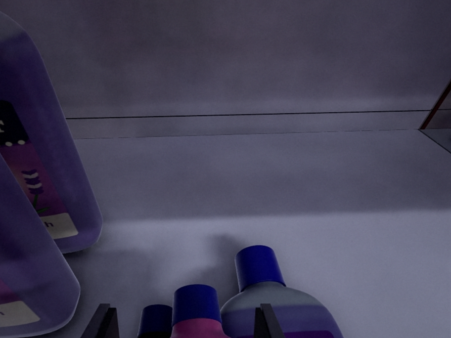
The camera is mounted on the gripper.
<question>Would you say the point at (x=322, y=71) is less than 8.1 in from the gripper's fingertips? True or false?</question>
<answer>False</answer>
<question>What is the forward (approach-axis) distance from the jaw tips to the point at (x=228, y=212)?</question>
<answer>20.0 cm</answer>
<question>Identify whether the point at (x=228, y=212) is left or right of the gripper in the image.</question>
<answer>Right</answer>
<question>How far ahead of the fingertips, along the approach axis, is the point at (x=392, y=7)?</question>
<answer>29.3 cm</answer>
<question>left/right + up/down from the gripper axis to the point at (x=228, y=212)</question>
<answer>Right by 4.3 cm / down by 3.9 cm</answer>
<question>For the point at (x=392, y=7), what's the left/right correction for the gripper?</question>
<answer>Right by 26.3 cm</answer>
